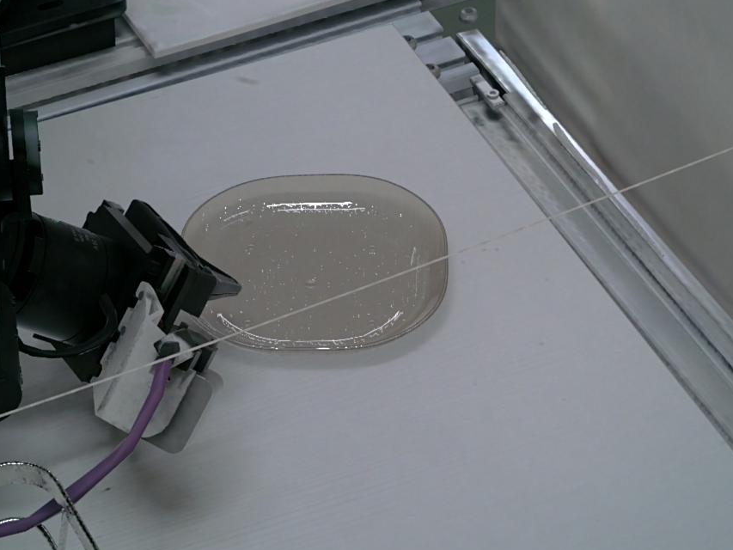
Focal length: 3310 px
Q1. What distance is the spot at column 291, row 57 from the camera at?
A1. 1.97m.

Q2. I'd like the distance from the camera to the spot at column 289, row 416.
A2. 1.74m.

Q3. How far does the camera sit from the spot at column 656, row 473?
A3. 1.71m.

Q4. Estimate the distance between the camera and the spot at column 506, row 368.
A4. 1.77m.

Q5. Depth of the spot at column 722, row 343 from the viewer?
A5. 1.83m.

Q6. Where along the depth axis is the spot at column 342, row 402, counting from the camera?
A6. 1.75m.

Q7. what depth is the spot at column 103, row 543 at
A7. 1.67m.

